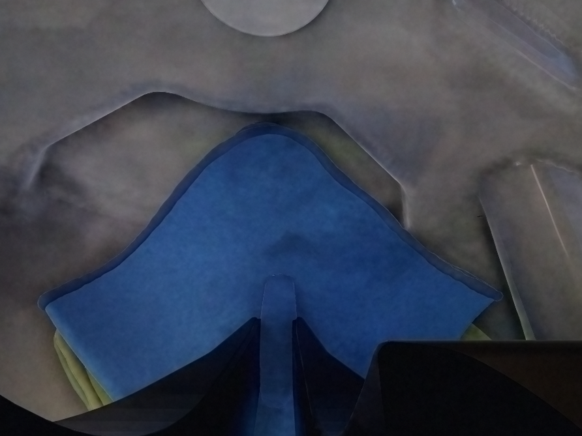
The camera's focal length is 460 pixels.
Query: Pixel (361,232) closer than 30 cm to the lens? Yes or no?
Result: yes
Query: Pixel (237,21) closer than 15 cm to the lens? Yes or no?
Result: yes
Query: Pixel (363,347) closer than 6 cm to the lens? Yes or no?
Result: no
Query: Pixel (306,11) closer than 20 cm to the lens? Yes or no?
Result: yes
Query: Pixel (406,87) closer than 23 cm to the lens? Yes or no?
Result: yes
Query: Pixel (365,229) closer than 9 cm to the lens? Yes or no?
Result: no
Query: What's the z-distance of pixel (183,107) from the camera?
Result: 13.2 cm
